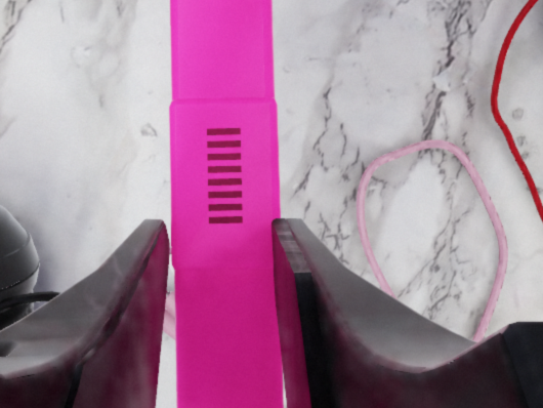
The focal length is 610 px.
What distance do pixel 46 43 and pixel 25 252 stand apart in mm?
99

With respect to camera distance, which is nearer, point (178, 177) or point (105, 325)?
point (105, 325)

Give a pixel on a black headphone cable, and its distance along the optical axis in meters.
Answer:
(18, 298), 0.215 meters

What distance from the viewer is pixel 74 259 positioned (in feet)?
0.928

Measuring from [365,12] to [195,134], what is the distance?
15.8 cm

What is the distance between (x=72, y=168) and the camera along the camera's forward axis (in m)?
0.277

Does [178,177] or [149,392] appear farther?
[178,177]

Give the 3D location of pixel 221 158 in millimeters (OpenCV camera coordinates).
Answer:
(-12, -11, 145)

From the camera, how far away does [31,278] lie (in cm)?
22.9

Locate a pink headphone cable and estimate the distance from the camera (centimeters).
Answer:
(500,236), 28.5 centimeters

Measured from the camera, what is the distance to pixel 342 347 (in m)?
0.084

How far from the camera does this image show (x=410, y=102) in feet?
0.918

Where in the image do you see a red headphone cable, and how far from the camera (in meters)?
(520, 161), 0.280 meters

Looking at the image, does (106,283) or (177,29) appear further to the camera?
(177,29)

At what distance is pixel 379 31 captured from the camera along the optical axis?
27.5 centimetres

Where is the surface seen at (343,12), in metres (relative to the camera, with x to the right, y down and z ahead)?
(0.032, -0.085, 0.273)

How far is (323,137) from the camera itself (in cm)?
28.0

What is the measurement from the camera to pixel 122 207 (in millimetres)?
280

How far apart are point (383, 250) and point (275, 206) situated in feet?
0.504

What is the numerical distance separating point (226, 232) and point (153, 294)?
0.089ft
